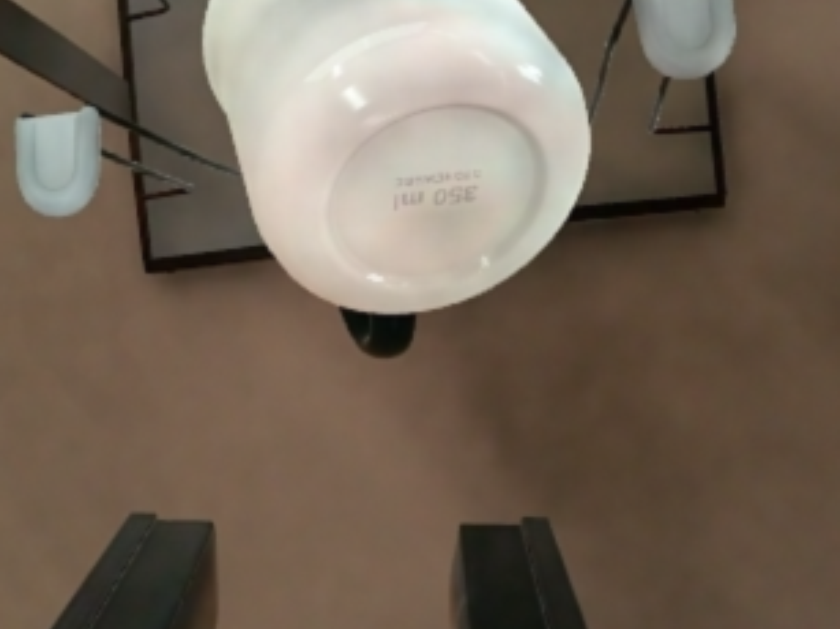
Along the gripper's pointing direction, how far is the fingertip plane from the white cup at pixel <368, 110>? ~6.2 centimeters
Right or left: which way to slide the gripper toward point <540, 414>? Right
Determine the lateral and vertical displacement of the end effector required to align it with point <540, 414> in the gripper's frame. 6.2 centimeters right / 3.6 centimeters down
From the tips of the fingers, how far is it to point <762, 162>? ~26.5 centimeters
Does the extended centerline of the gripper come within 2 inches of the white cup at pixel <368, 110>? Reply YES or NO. NO
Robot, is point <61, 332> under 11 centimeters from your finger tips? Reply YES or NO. NO
